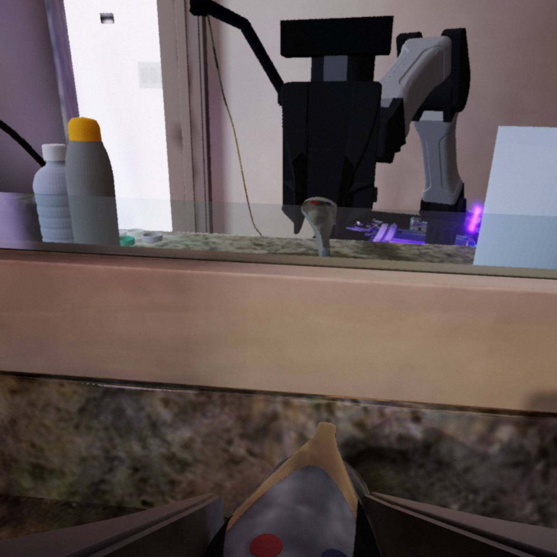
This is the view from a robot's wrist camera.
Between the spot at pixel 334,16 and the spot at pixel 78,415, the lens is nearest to the spot at pixel 334,16.
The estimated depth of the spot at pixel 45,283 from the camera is 182 mm.
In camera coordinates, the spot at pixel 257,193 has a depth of 174 mm.
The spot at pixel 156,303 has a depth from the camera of 180 mm.
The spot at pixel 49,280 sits 181 mm from the camera.
